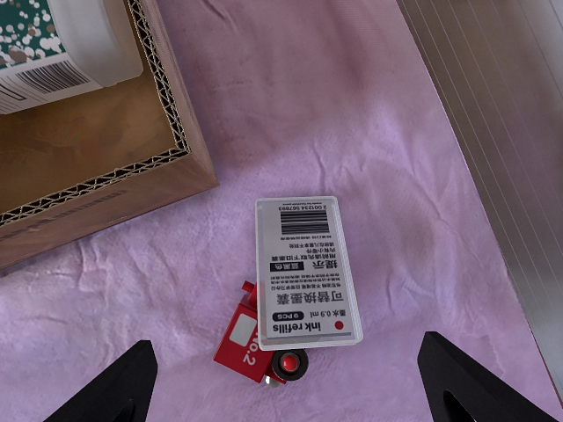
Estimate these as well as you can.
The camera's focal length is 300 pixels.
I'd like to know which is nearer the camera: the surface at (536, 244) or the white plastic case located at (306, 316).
the white plastic case located at (306, 316)
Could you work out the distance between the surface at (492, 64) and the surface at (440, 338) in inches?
about 16 inches
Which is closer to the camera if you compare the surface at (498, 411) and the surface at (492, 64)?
the surface at (498, 411)
